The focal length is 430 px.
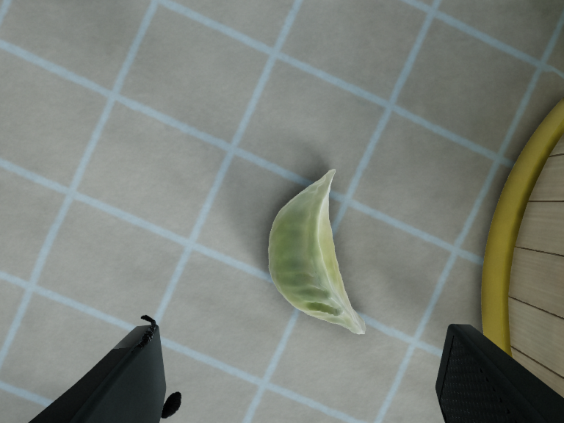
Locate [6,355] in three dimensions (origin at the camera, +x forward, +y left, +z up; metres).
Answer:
(0.161, 0.104, -0.054)

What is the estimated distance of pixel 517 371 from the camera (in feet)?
0.26

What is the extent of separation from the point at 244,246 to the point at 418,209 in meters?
0.07

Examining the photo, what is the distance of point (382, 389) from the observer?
167 millimetres

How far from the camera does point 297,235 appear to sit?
0.463ft

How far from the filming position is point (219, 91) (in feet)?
0.52

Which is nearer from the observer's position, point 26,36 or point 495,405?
point 495,405

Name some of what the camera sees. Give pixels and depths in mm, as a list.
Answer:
- green dumpling [303,245]: 137 mm

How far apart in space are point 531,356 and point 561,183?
58 millimetres

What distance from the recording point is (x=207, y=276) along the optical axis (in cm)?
16.2

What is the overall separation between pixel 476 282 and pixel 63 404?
0.15 meters

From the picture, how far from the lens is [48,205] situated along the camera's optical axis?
0.516ft

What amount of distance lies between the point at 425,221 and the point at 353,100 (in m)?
0.05

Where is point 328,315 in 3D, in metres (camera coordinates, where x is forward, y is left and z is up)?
(0.145, -0.016, -0.035)

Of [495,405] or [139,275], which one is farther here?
[139,275]

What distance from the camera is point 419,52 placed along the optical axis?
161 millimetres

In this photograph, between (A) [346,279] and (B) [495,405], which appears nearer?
(B) [495,405]

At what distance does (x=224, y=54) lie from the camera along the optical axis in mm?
158
